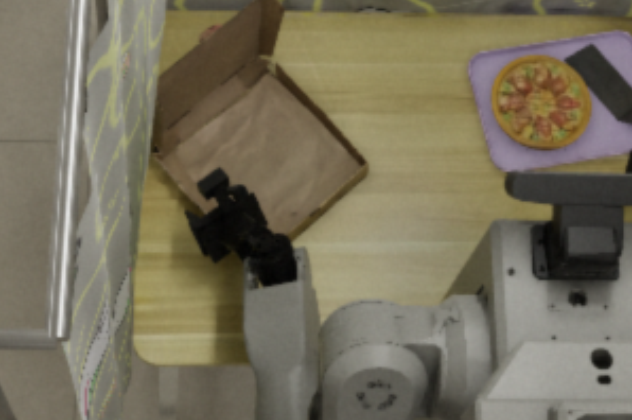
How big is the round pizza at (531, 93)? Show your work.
True size ≈ 16.8 cm
Edge pixels: (504, 66), (576, 138)
Size in pixels = √((576 − 504)² + (138 − 66)²) = 102 px
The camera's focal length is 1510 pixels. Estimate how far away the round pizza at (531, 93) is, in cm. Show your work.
Depth = focal length × true size ÷ size in pixels = 1510 × 16.8 ÷ 102 = 248.7 cm
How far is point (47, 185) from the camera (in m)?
3.16
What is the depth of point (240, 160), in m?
2.44
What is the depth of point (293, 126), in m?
2.48
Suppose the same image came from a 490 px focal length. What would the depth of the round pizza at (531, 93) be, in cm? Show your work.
Depth = focal length × true size ÷ size in pixels = 490 × 16.8 ÷ 102 = 80.7 cm
